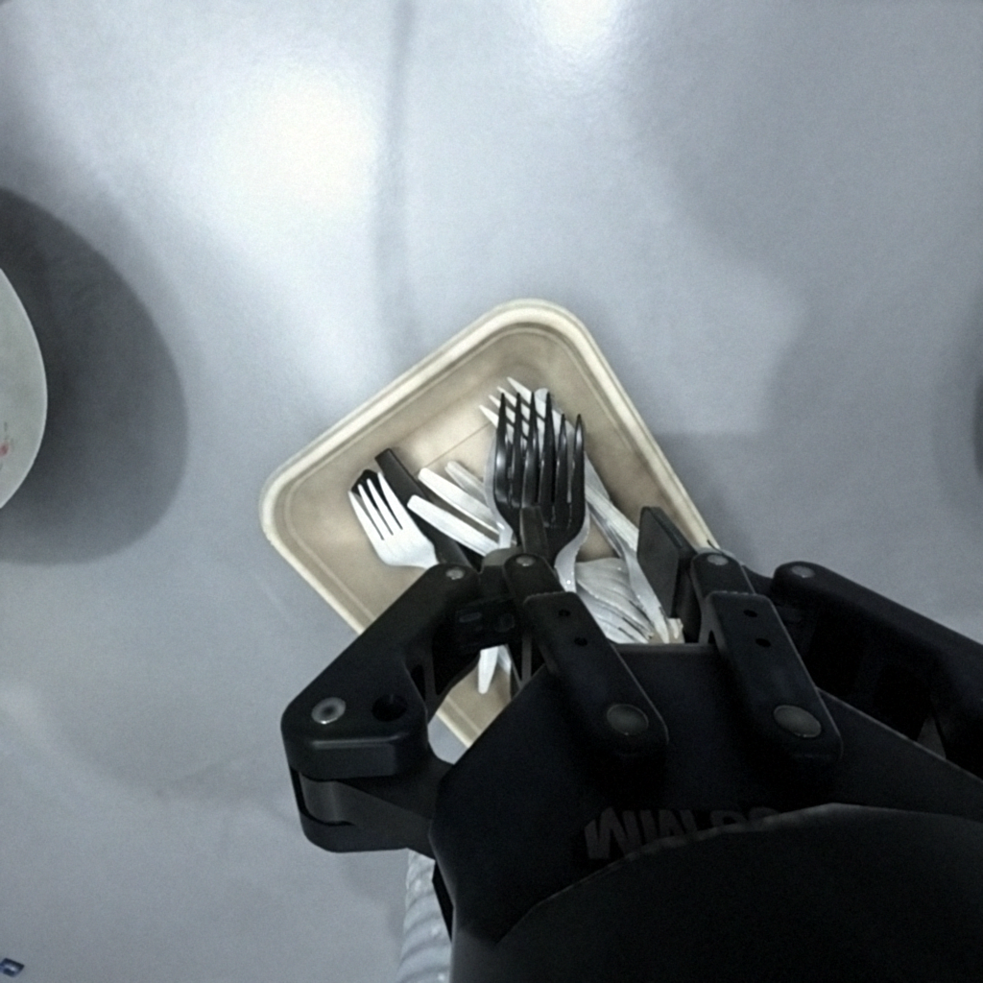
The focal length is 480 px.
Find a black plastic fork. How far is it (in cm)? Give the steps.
Position in the image: (563, 523)
Edge pixels: (521, 491), (584, 491)
Apparent span = 584 - 521 = 63 px
True span ~ 2.7 cm
Distance = focal length * true span / apparent span = 480 * 2.7 / 63 = 20.6 cm
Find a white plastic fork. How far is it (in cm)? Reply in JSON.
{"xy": [615, 576], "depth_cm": 24.0}
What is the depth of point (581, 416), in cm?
20.8
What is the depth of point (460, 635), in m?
0.121
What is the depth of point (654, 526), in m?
0.155
